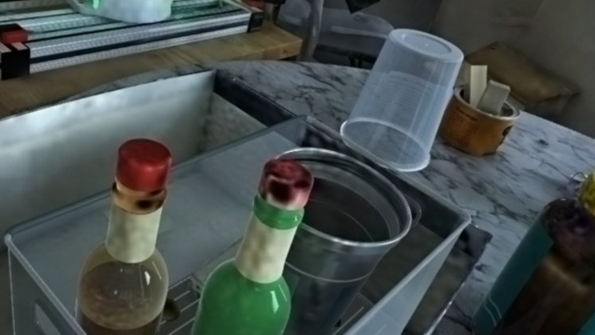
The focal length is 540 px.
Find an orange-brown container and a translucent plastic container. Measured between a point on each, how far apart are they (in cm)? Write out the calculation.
Orange-brown container: pixel (477, 133), depth ≈ 68.9 cm
Translucent plastic container: pixel (411, 103), depth ≈ 59.9 cm
Difference in the image plane ≈ 11.9 cm
Depth difference = 68.9 - 59.9 = 9.0 cm
Distance = sqrt(difference in the image plane^2 + depth difference^2) = sqrt(11.9^2 + 9.0^2) = 14.9 cm
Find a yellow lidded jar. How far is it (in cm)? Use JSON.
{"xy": [555, 285], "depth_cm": 36.6}
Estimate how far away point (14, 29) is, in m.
0.684
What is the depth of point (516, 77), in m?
2.149
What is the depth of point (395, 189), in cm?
36.2
